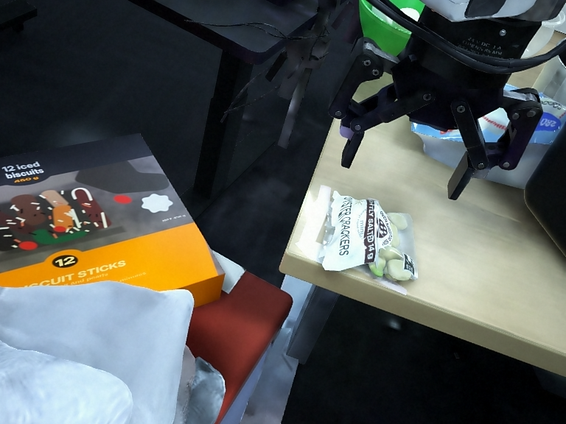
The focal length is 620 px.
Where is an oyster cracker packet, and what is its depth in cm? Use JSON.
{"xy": [388, 244], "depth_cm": 54.4}
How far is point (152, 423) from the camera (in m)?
0.384
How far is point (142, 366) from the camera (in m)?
0.400
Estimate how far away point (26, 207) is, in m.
0.686
